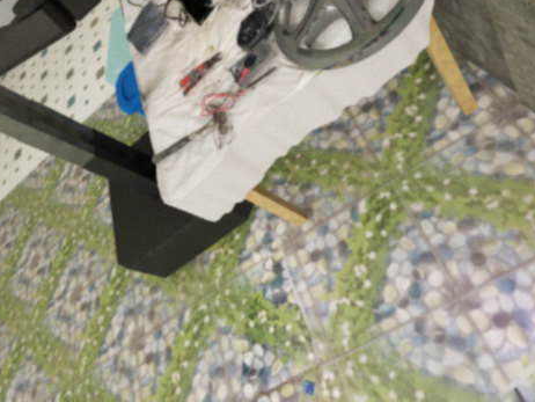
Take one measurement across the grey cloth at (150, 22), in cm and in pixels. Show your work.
Physical size ≈ 15.5 cm
Opposite edges: (133, 43), (160, 11)
Size in the image = √((160 − 133)² + (43 − 11)²) = 42 px
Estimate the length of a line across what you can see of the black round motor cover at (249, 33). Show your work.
Physical size ≈ 11.9 cm
Opposite edges: (237, 44), (268, 17)
Size in the image = √((268 − 237)² + (44 − 17)²) = 41 px
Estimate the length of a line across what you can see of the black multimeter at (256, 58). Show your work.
Physical size ≈ 13.1 cm
Opposite edges: (234, 79), (270, 46)
Size in the image = √((270 − 234)² + (79 − 46)²) = 49 px
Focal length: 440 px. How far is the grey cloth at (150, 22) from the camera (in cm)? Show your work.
Depth = focal length × physical size ÷ size in the image = 440 × 15.5 ÷ 42 = 162.4 cm
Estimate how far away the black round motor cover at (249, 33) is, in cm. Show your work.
Depth = focal length × physical size ÷ size in the image = 440 × 11.9 ÷ 41 = 127.7 cm
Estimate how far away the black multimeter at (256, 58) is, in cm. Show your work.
Depth = focal length × physical size ÷ size in the image = 440 × 13.1 ÷ 49 = 117.6 cm
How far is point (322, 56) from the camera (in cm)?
100.7
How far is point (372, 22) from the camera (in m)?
0.957
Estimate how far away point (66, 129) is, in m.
1.590
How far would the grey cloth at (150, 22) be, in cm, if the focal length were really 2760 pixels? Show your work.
Depth = focal length × physical size ÷ size in the image = 2760 × 15.5 ÷ 42 = 1018.6 cm
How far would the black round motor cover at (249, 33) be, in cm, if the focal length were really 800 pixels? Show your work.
Depth = focal length × physical size ÷ size in the image = 800 × 11.9 ÷ 41 = 232.2 cm
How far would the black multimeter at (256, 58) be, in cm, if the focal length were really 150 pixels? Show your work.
Depth = focal length × physical size ÷ size in the image = 150 × 13.1 ÷ 49 = 40.1 cm
